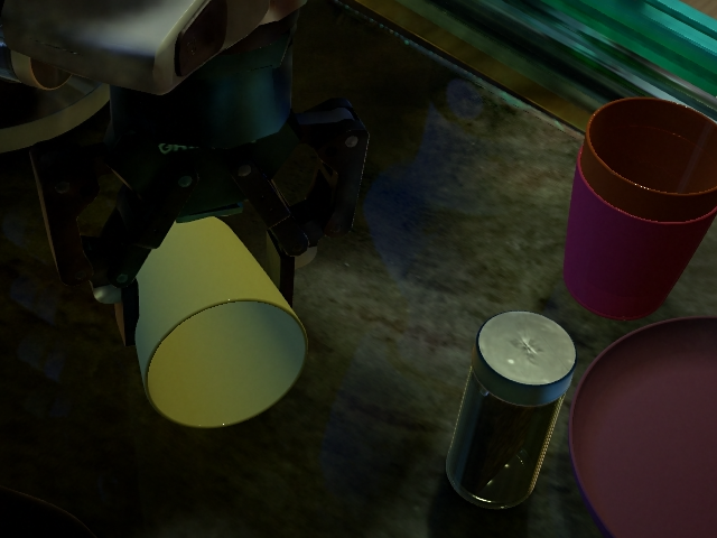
farther from camera: the spot at (329, 222) or the plastic cup at (652, 167)? -> That would be the plastic cup at (652, 167).
farther from camera: the spot at (199, 1) or the magenta cup at (648, 261)? -> That would be the magenta cup at (648, 261).
Is the spice bottle at (487, 466) less than 90 centimetres away from where the picture was taken? Return a boolean. -> True
Give me the depth of the spot at (199, 152). In cm, please. -> The depth is 56.0 centimetres.
At what distance from the camera does the spot at (484, 333) appear in cm? -> Close to 58.4 centimetres.
How distant is the plastic cup at (652, 167) from the magenta cup at (648, 261) in cm? -> Estimated: 6.7 centimetres.
Does the spot at (151, 148) sit beyond the 30 centimetres mark from the camera? Return a boolean. -> True
How far from the camera would you say the spot at (270, 178) is in cm? -> It's about 58.4 centimetres away.
